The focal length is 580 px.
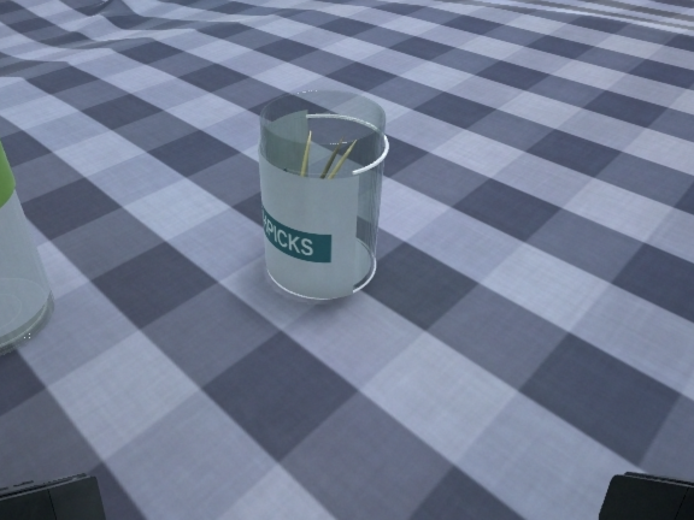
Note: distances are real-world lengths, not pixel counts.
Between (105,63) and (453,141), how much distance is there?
0.911 feet

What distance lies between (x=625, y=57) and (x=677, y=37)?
7.1cm

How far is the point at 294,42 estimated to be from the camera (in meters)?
0.477

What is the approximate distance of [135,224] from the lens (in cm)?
27.5

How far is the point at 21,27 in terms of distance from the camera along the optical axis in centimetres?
58.8

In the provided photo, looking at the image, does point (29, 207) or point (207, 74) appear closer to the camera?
point (29, 207)

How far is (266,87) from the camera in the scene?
0.406m

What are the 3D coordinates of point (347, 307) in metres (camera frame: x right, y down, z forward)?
(0.000, 0.019, 0.236)

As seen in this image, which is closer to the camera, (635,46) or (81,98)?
(81,98)

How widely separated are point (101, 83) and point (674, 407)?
15.45 inches

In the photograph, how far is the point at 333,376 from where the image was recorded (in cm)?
20.8

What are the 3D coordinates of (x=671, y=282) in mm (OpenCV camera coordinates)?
(135, 9, 255)

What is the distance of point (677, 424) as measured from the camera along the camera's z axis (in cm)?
19.9

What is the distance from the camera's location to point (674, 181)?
31.9 centimetres

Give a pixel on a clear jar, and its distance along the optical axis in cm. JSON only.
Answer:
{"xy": [10, 294], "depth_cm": 19.8}

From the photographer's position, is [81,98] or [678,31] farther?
[678,31]

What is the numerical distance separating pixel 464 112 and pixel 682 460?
24.8 cm

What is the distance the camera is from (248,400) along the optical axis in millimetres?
198
